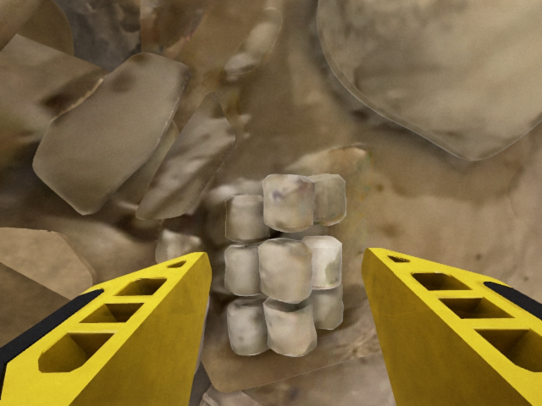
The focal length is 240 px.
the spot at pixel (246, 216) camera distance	21.1 centimeters
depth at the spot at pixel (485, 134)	22.3 centimeters
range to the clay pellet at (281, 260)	18.6 centimeters
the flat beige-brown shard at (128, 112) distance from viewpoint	18.7 centimeters
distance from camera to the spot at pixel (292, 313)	19.4 centimeters
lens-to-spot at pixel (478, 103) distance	19.9 centimeters
